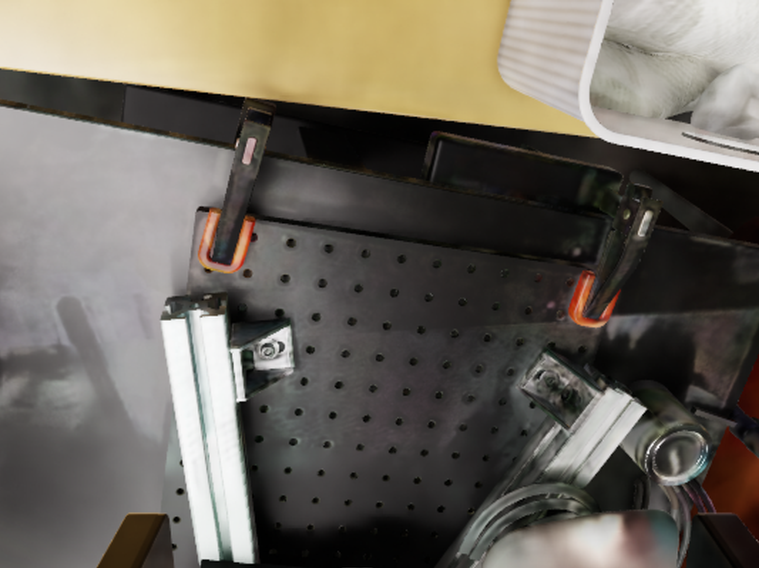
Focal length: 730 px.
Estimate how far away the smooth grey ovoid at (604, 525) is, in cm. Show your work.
Real size ~ 14.9 cm
Opposite edges: (473, 525), (677, 525)
Apparent size = 677 - 473 = 204 px
Distance from the camera = focal length * real size / apparent size = 730 * 14.9 / 204 = 53.3 cm
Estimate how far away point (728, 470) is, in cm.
80.2
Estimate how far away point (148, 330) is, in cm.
50.3
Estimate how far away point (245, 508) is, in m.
0.507
